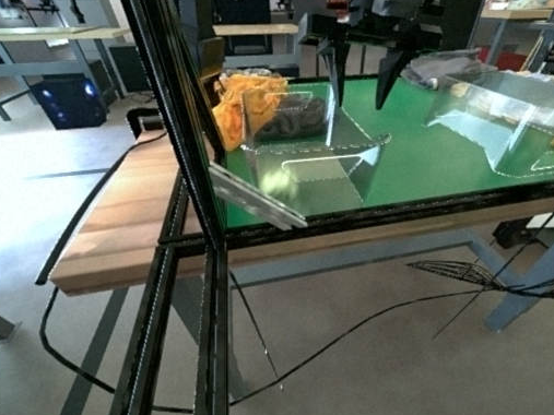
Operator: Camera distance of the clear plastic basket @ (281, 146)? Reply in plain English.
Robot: Approximately 49.4 cm.
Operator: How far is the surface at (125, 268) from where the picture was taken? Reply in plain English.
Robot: Close to 29.6 cm.
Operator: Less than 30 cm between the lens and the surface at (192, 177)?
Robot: yes
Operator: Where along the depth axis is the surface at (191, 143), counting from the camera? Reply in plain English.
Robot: About 21.3 cm from the camera.
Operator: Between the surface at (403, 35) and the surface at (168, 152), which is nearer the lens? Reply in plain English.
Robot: It's the surface at (403, 35).
